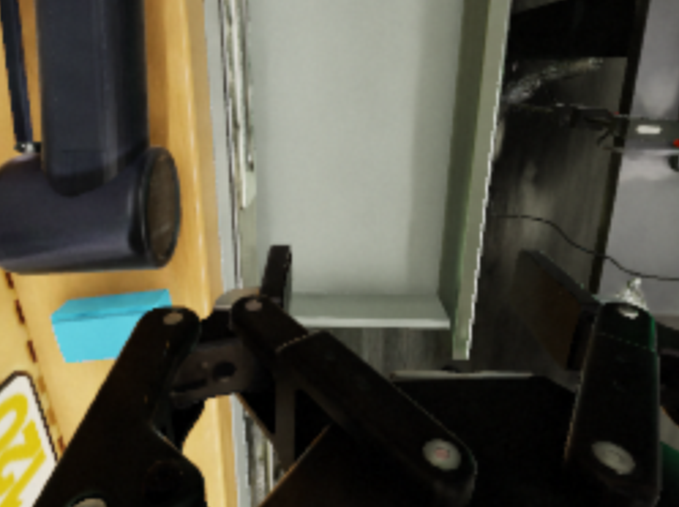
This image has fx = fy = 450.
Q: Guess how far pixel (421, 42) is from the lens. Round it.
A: 0.44 m
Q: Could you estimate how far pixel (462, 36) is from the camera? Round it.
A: 0.43 m
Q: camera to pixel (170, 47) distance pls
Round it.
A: 0.21 m
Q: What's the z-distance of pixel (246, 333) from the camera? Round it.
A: 0.10 m
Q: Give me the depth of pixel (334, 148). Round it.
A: 0.48 m
